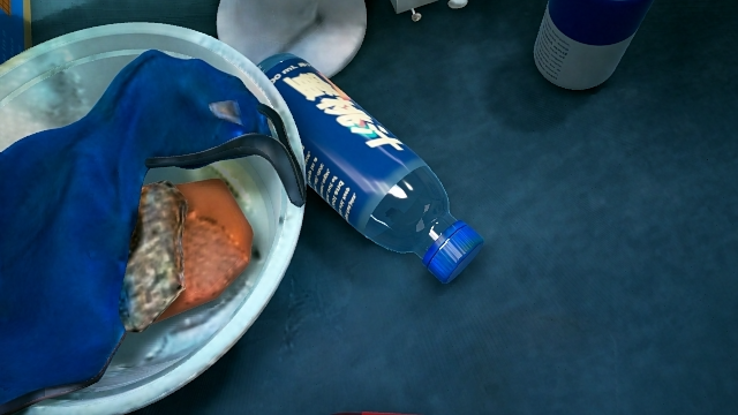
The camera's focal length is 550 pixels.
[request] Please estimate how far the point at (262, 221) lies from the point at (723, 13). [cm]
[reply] about 41.5 cm
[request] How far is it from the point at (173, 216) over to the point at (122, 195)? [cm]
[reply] about 3.5 cm
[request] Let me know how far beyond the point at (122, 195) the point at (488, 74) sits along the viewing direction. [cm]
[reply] about 8.6 cm
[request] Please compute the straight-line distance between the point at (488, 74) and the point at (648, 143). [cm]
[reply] about 13.4 cm
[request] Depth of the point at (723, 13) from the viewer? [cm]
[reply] about 45.9 cm
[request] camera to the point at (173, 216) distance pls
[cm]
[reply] about 37.6 cm
